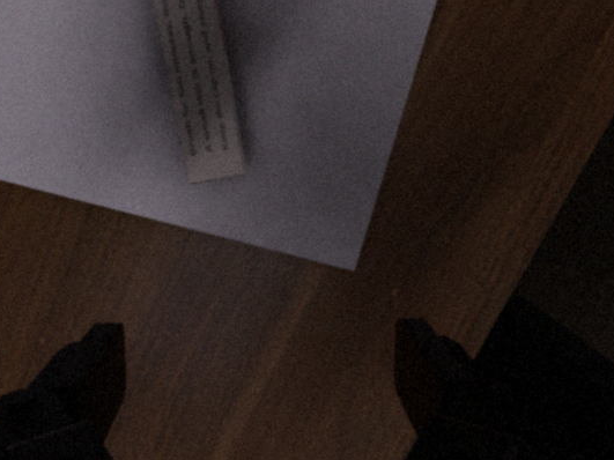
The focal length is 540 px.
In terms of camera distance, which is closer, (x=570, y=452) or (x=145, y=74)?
(x=570, y=452)

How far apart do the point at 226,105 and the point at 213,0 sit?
0.050m

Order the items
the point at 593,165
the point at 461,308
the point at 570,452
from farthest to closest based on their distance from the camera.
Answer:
the point at 593,165 > the point at 461,308 > the point at 570,452

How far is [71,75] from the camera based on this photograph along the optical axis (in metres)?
0.282

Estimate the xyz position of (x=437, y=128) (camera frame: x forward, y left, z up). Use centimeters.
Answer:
(30.9, -7.4, 5.8)

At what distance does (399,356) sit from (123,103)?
0.698ft

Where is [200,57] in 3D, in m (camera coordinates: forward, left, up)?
(0.254, 0.051, 0.083)

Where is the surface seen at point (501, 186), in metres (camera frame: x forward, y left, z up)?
(0.320, -0.112, 0.026)

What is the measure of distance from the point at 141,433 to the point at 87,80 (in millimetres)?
212

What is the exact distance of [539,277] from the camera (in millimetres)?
1289

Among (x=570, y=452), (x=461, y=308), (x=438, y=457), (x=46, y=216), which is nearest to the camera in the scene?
(x=438, y=457)

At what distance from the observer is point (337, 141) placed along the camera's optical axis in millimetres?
303

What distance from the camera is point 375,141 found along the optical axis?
0.304 meters

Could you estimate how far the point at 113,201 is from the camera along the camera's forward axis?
0.299 metres

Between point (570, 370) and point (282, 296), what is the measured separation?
1.375ft

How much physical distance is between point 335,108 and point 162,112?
96 mm

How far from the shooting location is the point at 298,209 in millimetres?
309

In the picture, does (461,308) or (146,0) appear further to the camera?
(461,308)

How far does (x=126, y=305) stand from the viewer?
317mm

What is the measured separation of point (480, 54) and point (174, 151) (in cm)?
17.9

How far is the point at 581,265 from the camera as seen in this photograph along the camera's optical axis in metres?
1.291

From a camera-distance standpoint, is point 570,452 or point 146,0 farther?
point 146,0

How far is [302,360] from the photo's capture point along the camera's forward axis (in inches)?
13.15
